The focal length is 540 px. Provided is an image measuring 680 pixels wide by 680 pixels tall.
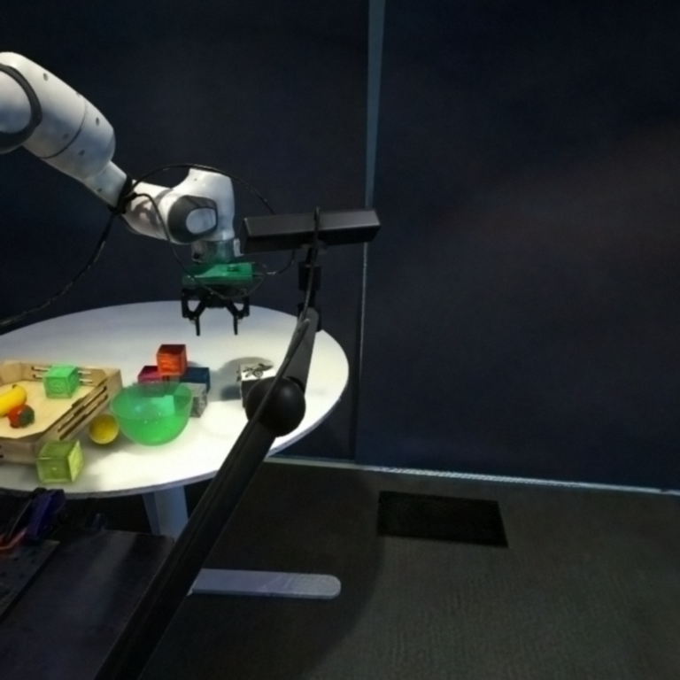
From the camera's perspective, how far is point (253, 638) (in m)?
1.485

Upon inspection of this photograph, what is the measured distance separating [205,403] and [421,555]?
1.002 meters

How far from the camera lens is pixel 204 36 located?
1.653 m

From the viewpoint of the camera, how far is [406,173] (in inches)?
67.63

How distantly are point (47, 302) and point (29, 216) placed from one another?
124.3cm

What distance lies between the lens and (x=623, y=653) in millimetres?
1466

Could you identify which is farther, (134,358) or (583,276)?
(583,276)

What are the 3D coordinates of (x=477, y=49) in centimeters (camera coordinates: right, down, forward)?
(40.1, -84.7, 156.7)

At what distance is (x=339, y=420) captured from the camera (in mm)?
2138

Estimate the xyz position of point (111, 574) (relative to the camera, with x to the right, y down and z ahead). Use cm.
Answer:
(-30.1, 30.8, 70.9)

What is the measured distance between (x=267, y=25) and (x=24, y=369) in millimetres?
1202

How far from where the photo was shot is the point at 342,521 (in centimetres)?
191.8

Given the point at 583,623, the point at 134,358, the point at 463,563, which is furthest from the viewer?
the point at 463,563

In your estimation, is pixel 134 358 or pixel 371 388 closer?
pixel 134 358

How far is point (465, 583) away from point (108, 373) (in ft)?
4.039

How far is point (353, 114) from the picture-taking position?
5.569 feet

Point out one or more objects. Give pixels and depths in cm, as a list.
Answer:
- green bowl (139,415): 109.3 cm
- red-orange block (170,361): 118.6 cm
- light green block (68,459): 91.4 cm
- yellow lemon (104,429): 101.6 cm

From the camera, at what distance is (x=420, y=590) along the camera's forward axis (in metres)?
1.648
